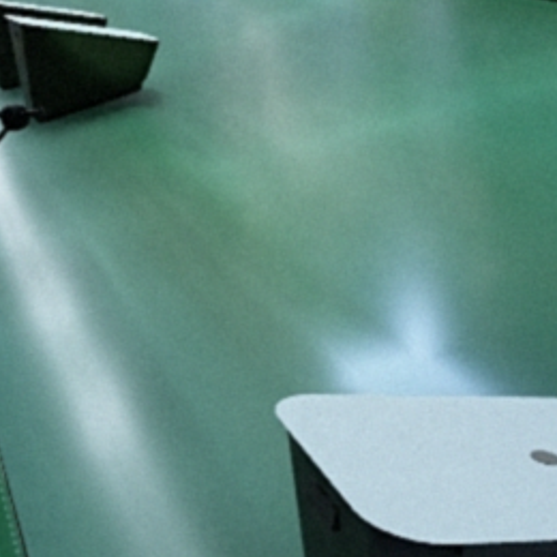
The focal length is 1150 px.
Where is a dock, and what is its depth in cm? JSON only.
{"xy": [106, 73], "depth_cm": 54.1}
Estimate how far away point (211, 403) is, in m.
0.265
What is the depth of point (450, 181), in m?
0.382
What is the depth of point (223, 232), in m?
0.370
